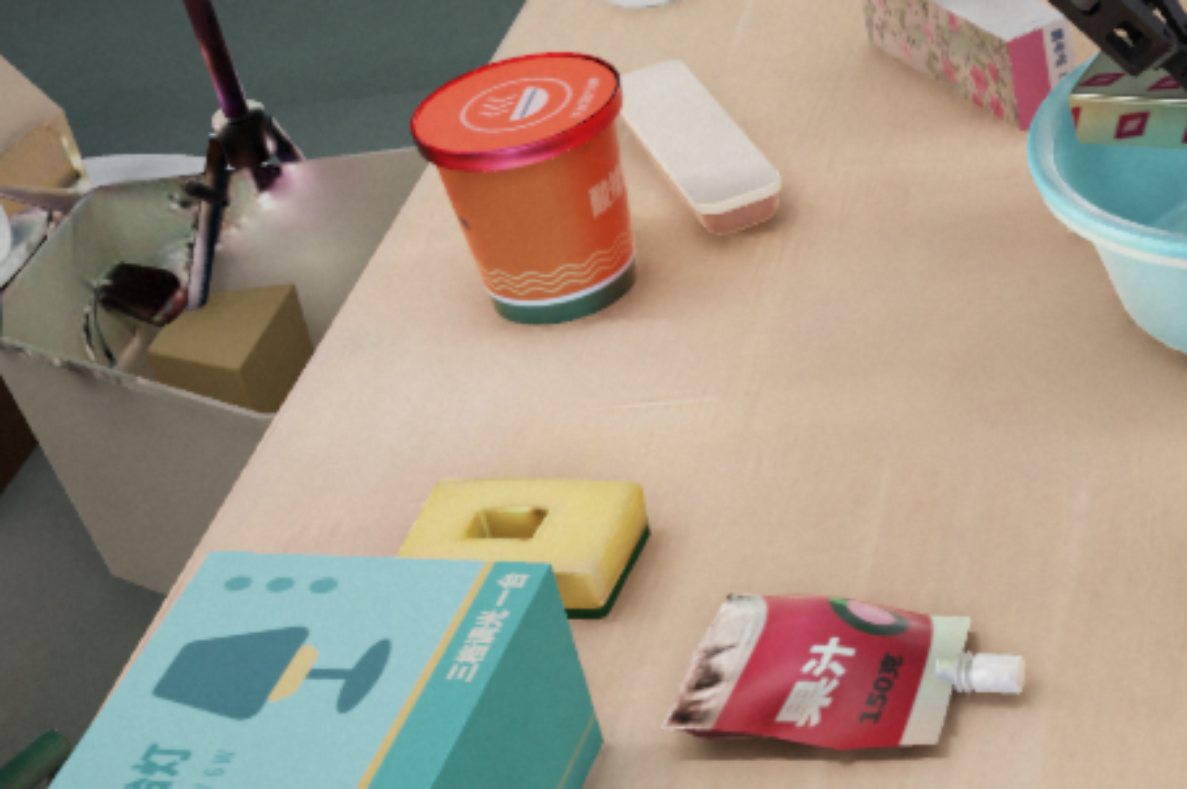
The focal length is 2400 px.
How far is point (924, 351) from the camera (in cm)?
117.3
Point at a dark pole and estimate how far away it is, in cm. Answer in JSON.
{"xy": [241, 121], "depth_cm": 240.0}
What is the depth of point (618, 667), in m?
1.006
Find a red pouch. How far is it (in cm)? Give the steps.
Pixel: (764, 688)
Opposite edges: (690, 661), (972, 683)
Apparent span = √((972 - 690)² + (683 - 661)²) = 283 px
Real span ≈ 11.4 cm
Distance = focal length · real span / apparent span = 2400 · 11.4 / 283 = 96.7 cm
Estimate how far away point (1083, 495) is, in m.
1.050
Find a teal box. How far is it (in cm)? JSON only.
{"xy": [573, 751], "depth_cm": 93.6}
